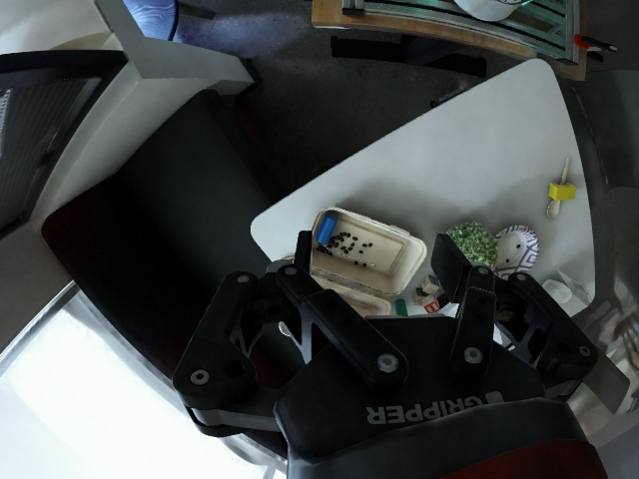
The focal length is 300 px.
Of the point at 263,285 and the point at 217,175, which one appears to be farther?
the point at 217,175

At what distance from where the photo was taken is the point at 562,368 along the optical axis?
0.070 metres

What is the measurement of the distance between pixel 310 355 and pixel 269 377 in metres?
1.243

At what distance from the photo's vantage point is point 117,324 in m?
0.780

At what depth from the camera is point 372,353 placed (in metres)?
0.074

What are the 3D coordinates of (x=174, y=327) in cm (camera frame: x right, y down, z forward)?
(-50.0, 30.4, 91.6)

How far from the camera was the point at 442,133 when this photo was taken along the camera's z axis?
51.2 centimetres

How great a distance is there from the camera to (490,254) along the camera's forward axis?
1.653 ft

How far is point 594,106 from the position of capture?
627 mm

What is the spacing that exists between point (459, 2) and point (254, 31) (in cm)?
99.0

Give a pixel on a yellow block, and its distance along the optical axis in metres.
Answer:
(559,193), 0.496 metres

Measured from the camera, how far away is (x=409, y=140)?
52.8 cm

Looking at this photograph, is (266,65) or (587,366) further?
(266,65)

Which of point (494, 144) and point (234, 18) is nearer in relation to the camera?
point (494, 144)

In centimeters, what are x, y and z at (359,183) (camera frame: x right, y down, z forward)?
(8.0, -11.2, 58.1)

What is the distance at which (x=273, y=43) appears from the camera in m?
1.064

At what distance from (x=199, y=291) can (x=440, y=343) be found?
1.112 m

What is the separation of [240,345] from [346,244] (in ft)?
1.818

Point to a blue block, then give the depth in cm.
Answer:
[324,239], 61.4 cm
